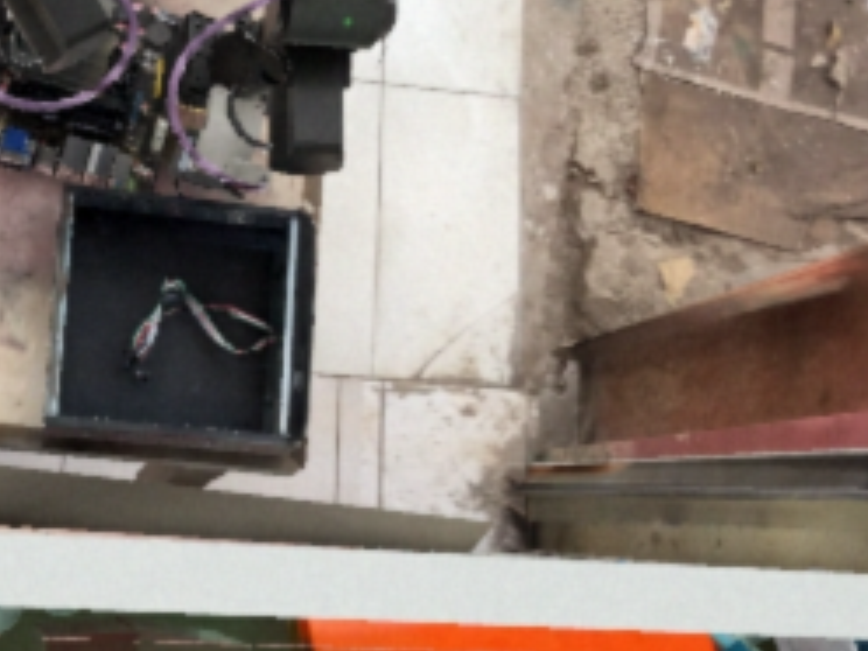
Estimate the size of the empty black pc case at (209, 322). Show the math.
Actual span: about 20.4 cm
Edges: (53, 309), (314, 331)
Span in pixels = sqrt((314 - 53)^2 + (331 - 309)^2) = 262 px
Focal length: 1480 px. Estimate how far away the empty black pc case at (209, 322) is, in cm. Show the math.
Depth = focal length * actual span / span in pixels = 1480 * 20.4 / 262 = 115.2 cm
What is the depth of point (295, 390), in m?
1.140
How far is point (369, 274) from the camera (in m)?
1.931
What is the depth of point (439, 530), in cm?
158.1
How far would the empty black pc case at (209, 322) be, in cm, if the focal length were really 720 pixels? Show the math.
Depth = focal length * actual span / span in pixels = 720 * 20.4 / 262 = 56.1 cm
